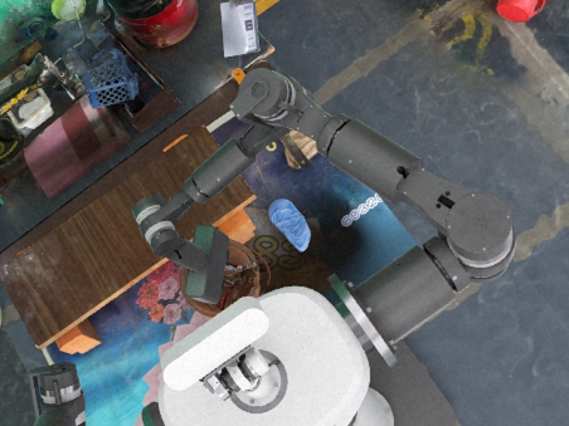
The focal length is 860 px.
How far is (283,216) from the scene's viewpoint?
6.514 ft

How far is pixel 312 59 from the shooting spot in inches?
117.09

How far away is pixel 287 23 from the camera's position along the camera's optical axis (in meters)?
3.030

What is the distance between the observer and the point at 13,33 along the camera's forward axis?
2277 millimetres

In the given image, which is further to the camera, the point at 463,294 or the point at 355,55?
the point at 355,55

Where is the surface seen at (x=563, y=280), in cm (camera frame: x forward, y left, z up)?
(262.4, -83.8, -20.4)

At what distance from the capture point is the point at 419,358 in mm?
2640

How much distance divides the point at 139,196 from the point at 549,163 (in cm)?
140.5

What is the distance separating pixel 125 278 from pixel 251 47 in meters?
0.672

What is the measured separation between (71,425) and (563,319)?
63.03 inches

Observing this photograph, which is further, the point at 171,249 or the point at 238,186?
the point at 238,186

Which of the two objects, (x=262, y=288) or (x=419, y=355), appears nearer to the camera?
(x=262, y=288)

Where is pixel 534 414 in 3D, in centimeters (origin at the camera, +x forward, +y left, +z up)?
(253.9, -72.6, -58.5)

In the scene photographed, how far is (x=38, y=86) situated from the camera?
2049 mm

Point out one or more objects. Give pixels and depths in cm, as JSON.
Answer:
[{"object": "red plastic mug", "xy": [523, 3], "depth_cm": 277.1}]

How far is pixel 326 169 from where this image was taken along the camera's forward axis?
2018 mm

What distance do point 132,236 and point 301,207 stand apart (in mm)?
395

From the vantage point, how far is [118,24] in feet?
6.970
